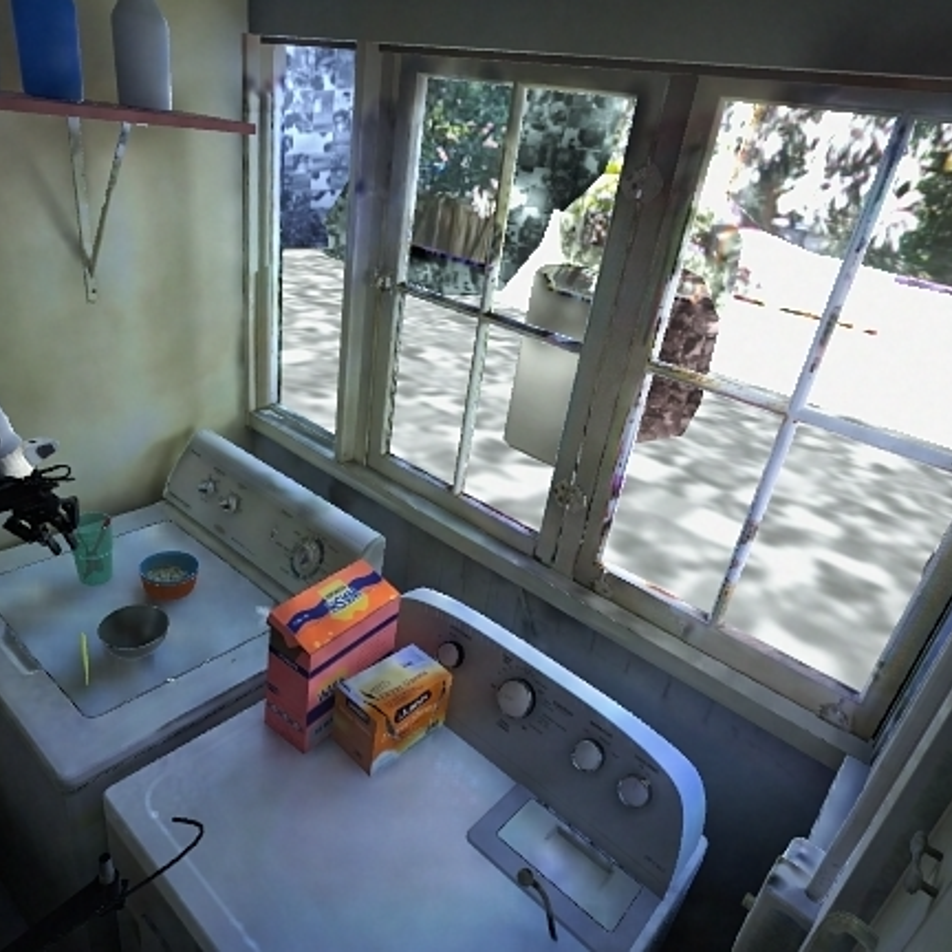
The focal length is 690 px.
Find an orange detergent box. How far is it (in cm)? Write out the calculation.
Pixel: (344, 646)
Edges: (264, 717), (376, 572)
Size in the image = sqrt((376 - 264)^2 + (717 - 572)^2) = 183 px
Physical size: about 31.6 cm
Depth = focal length * physical size / size in the image = 690 * 31.6 / 183 = 119.1 cm
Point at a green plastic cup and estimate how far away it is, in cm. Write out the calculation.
Pixel: (93, 567)
Edges: (89, 585), (95, 511)
Size in the image = sqrt((95 - 89)^2 + (585 - 511)^2) = 74 px
Physical size: about 15.7 cm
Depth = focal length * physical size / size in the image = 690 * 15.7 / 74 = 146.4 cm
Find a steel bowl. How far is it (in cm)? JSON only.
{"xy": [142, 622], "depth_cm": 136.2}
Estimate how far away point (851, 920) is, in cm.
54.4
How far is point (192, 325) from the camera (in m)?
1.76
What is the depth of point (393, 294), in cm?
156.6
